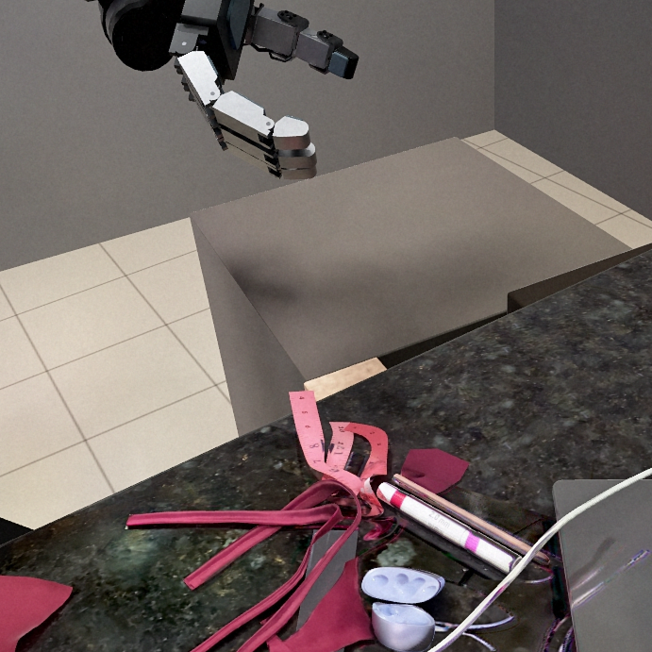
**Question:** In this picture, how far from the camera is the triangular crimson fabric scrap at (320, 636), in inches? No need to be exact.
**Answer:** 27

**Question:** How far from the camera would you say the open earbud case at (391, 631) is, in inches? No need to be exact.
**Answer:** 26

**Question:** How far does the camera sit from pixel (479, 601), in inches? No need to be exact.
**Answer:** 27

